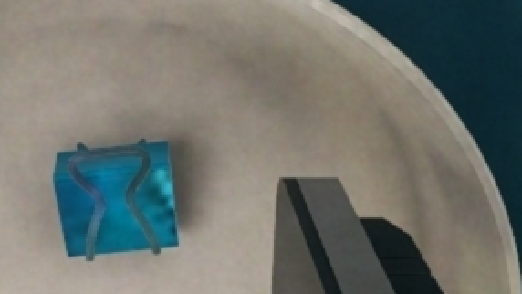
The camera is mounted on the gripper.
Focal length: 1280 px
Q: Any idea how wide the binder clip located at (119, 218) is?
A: About 20mm.
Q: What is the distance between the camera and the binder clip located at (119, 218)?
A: Around 222mm.
